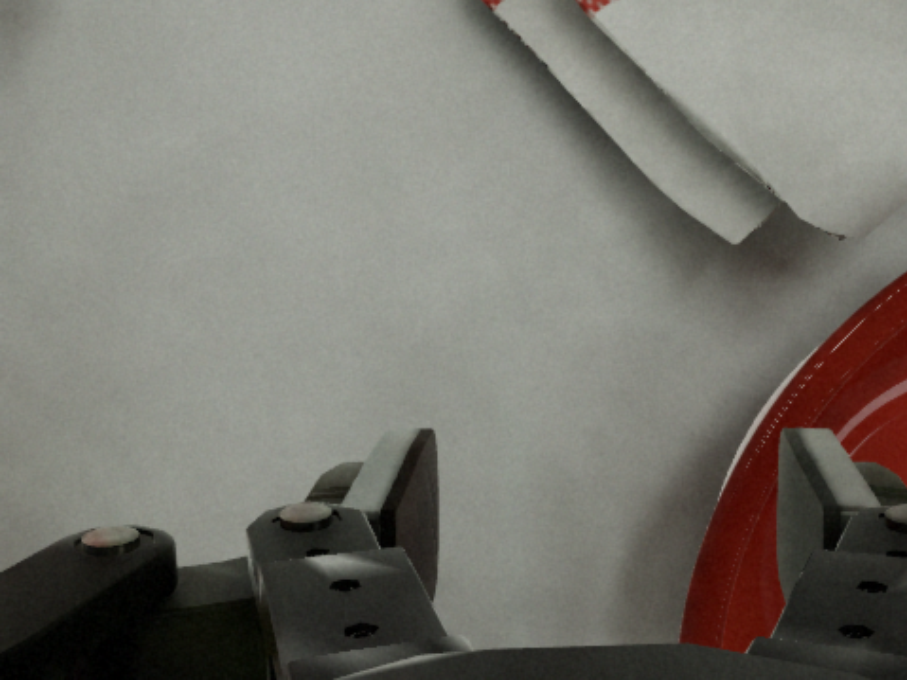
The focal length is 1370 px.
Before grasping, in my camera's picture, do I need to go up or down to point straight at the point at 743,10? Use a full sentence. In image space, the end effector points at the point at 743,10 after moving up.
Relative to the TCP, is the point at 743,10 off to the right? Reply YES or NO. YES
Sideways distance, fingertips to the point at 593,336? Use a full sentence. The lateral shift required before the jaws line up with the point at 593,336 is 0.3 cm left.
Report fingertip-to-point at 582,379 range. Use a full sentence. The straight-line distance between the gripper tips and the point at 582,379 is 9.6 cm.
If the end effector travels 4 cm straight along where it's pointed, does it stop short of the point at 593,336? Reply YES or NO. YES
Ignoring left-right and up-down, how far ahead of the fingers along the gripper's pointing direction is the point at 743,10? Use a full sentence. Depth-wise, along the approach, the point at 743,10 lies in front of the fingers by 6.5 cm.
